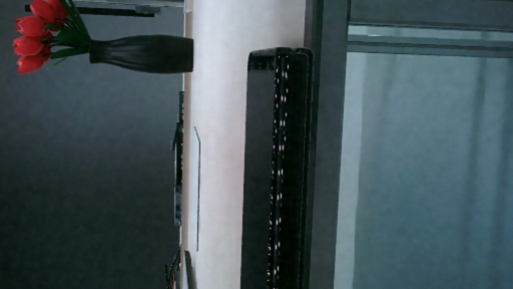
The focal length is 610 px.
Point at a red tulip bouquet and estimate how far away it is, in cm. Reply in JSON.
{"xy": [54, 11], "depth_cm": 113.1}
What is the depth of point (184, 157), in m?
1.39
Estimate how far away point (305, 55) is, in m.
0.19
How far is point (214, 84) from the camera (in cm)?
61.7
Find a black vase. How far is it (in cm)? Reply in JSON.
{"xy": [151, 52], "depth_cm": 117.7}
